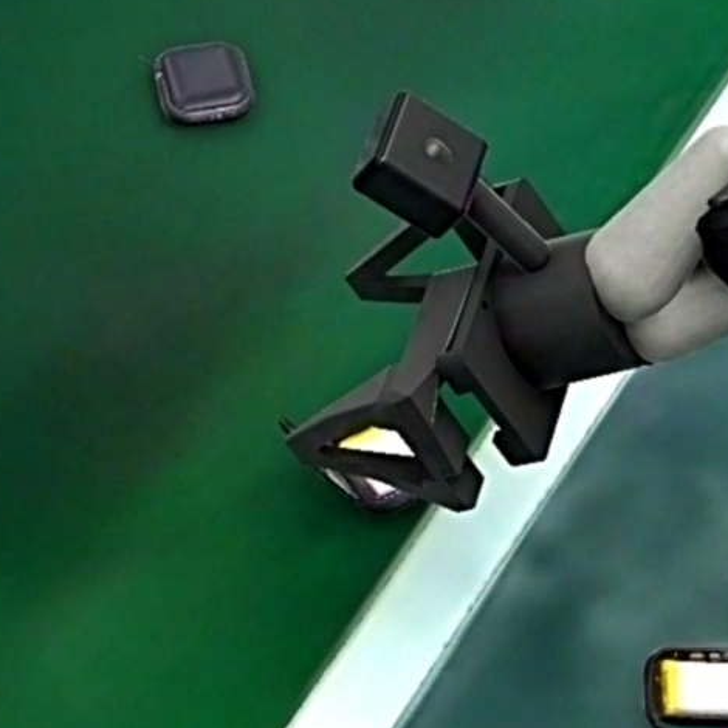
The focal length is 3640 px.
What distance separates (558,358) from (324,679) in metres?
0.17

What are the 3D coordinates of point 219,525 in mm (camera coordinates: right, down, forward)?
(-61, 69, 1541)

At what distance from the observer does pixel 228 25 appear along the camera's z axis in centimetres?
175.2

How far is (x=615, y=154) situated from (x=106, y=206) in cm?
23.8

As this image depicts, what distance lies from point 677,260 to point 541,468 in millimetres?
198

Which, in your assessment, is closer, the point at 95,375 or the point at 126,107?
the point at 95,375

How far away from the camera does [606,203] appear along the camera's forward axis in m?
1.67

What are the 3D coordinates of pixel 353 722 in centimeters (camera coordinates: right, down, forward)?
(-0.4, 14.4, 146.3)

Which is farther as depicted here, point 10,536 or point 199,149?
point 199,149

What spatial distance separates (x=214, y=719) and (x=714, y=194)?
30.1 cm

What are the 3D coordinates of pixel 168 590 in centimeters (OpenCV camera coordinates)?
(-8.2, 9.5, 151.7)

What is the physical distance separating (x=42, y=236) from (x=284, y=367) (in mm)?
137

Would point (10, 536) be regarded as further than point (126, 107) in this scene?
No

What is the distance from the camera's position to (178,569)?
5.004 ft

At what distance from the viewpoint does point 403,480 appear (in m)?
1.43

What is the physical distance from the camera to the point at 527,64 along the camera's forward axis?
1734mm

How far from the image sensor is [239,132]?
5.585 feet

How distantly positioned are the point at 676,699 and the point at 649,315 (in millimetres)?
170

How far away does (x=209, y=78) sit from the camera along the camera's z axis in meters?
1.71

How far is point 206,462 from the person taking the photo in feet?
5.13

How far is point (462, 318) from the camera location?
1.40 meters
